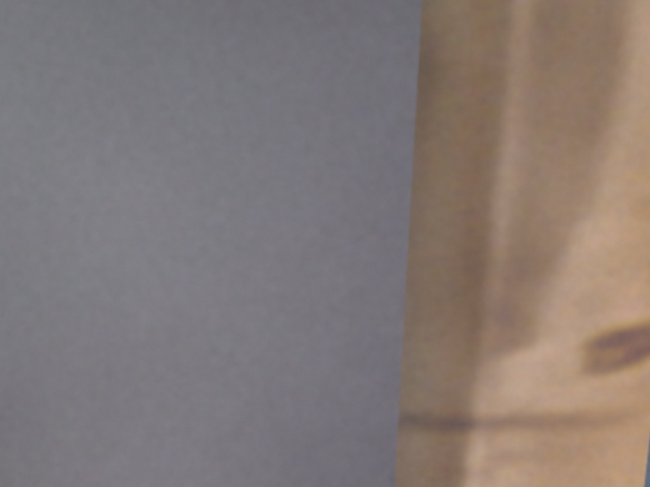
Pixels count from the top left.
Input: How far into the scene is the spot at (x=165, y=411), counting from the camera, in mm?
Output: It's about 136mm away.
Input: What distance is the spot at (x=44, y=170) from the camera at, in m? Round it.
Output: 0.12m or so.
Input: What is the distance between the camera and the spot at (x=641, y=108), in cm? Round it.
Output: Looks like 15cm.
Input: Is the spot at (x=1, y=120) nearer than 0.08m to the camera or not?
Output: Nope.
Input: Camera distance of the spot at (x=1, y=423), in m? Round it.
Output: That's 0.14m.
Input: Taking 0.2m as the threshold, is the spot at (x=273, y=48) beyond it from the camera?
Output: Nope.
